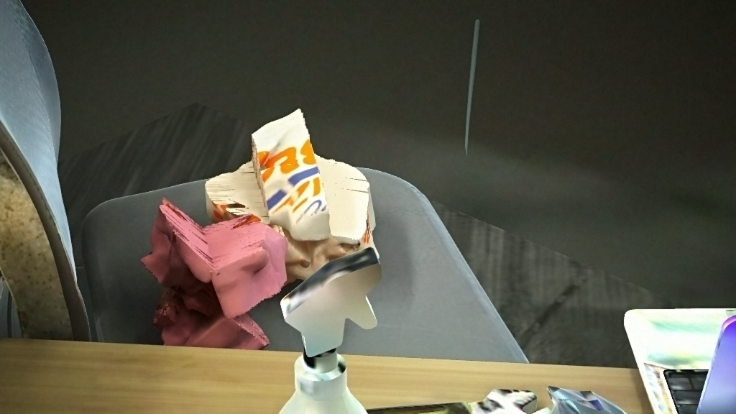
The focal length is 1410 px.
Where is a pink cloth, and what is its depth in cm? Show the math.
Position in the image: (191, 305)
Opposite edges: (145, 268), (279, 292)
Apparent span = sqrt((279 - 145)^2 + (292 - 268)^2) = 136 px
Real span: about 13.0 cm
Distance = focal length * real span / apparent span = 1410 * 13.0 / 136 = 134.8 cm
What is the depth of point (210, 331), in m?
1.310
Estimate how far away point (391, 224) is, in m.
1.601
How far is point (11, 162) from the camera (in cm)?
110.2
